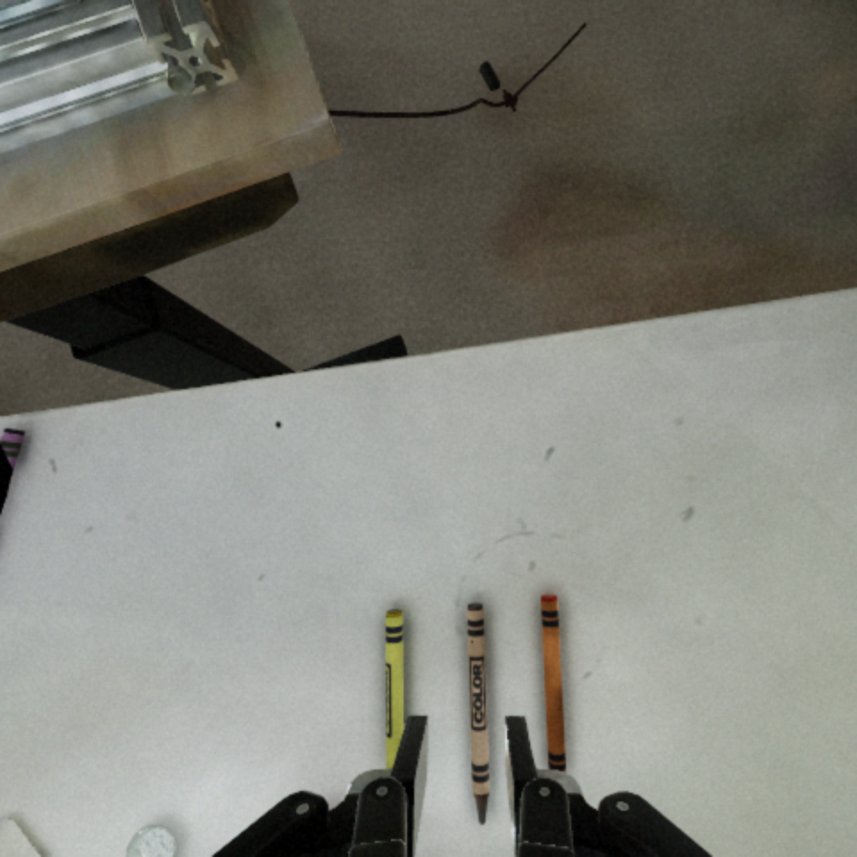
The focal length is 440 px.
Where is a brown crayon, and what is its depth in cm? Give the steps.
Pixel: (477, 754)
Edges: (475, 601), (482, 824)
Apparent span = √((482 − 475)² + (824 − 601)²) = 223 px
True span ≈ 9.4 cm
Distance from the camera = focal length × true span / apparent span = 440 × 9.4 / 223 = 18.5 cm
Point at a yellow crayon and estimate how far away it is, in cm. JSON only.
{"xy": [393, 634], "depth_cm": 19.8}
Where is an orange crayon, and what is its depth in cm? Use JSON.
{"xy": [552, 706], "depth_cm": 19.4}
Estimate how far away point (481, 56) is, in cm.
122.2
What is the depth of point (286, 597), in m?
0.209
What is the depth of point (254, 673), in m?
0.204
